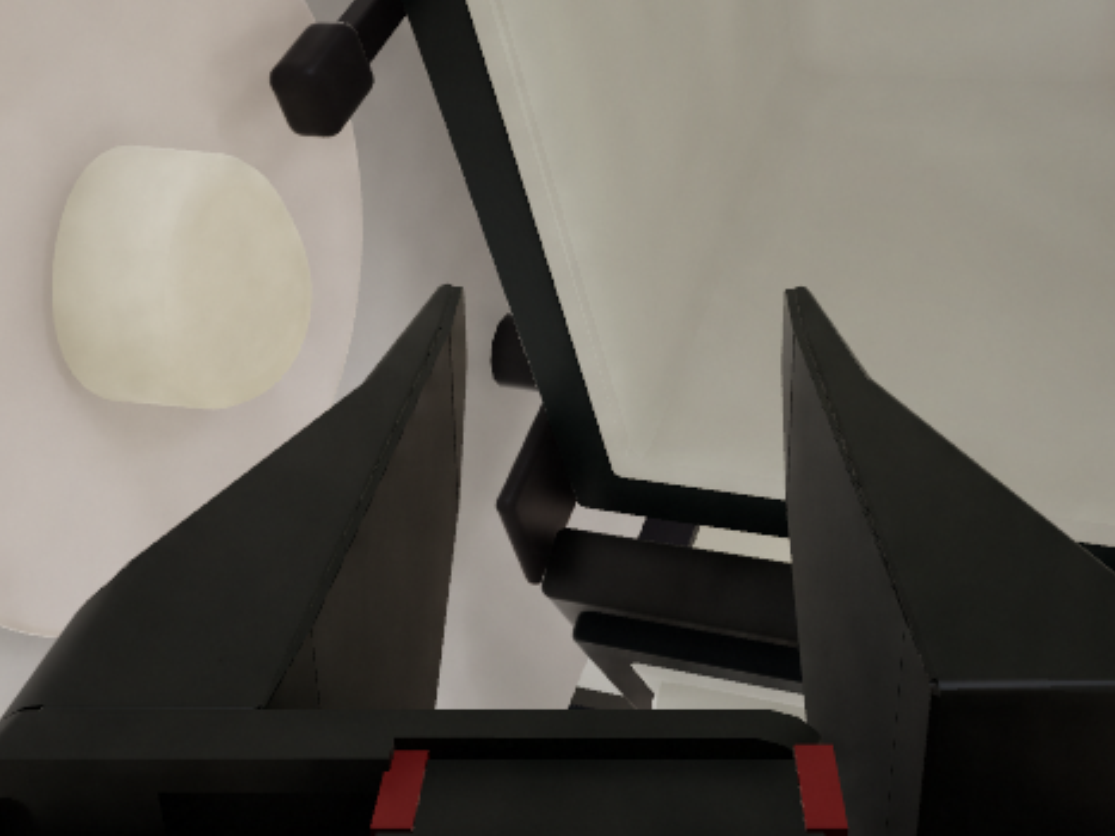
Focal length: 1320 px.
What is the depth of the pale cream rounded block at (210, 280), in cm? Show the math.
Physical size: about 5.6 cm
Endpoints: (52, 266), (312, 290)
Apparent size = sqrt((312 - 52)^2 + (290 - 266)^2) = 261 px
Depth = focal length * physical size / apparent size = 1320 * 5.6 / 261 = 28.3 cm
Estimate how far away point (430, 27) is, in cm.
32.9
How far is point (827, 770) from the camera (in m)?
0.090
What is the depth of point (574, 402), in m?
0.424
